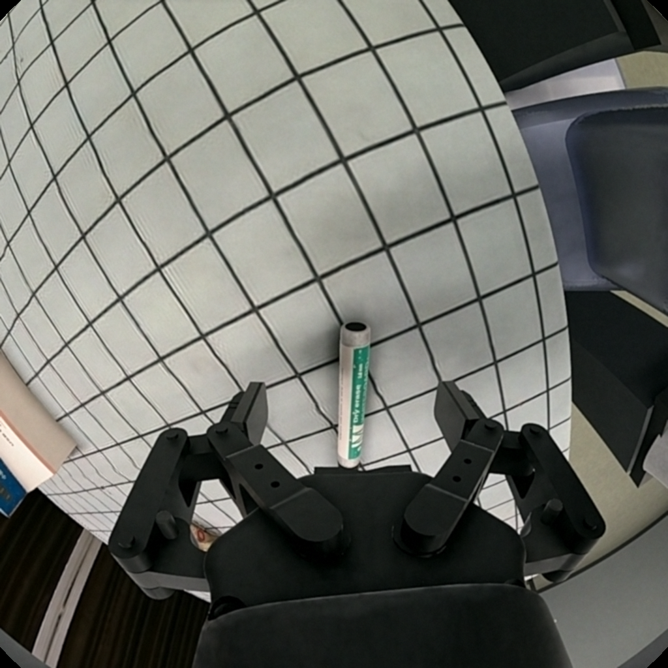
For alignment with the surface at [406, 141], would you move the gripper left or right? Format: JSON
Answer: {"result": "right"}
For alignment with the surface at [524, 160], would you move the gripper left or right? Format: JSON
Answer: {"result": "right"}
For alignment with the surface at [591, 270], would you move the gripper left or right? Format: JSON
Answer: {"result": "right"}
how to center the jaws on the marker @ [350, 344]? left or right, up or down, how much
Measure in mm. Format: JSON Count right and down as positive.
Answer: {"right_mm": -1, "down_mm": -23}
The marker @ [350, 344] — depth in mm? Format: JSON
Answer: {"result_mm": 161}
